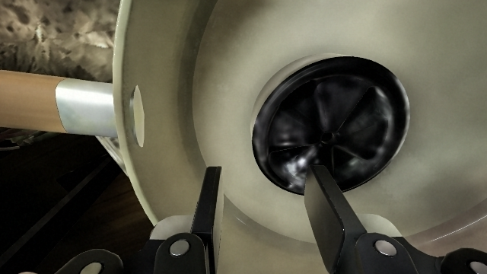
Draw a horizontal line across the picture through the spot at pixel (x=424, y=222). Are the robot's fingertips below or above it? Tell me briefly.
The robot's fingertips appear above the spot at pixel (x=424, y=222) in the picture.
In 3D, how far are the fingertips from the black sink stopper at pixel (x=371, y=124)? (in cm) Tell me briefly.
Looks like 7.2 cm.
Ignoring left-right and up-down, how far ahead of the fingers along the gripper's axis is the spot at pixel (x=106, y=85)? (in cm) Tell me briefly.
The spot at pixel (x=106, y=85) is 1.6 cm ahead.
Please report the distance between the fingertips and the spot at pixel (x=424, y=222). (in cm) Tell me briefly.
Something like 17.4 cm.
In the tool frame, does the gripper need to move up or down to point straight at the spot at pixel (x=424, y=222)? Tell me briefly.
Go down.
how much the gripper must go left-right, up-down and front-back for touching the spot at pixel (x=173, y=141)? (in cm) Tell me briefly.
Shift 5.3 cm left, 0.0 cm up and 4.1 cm forward.
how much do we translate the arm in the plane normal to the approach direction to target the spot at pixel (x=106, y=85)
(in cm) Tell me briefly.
Move the gripper 7.1 cm left and 4.1 cm up.
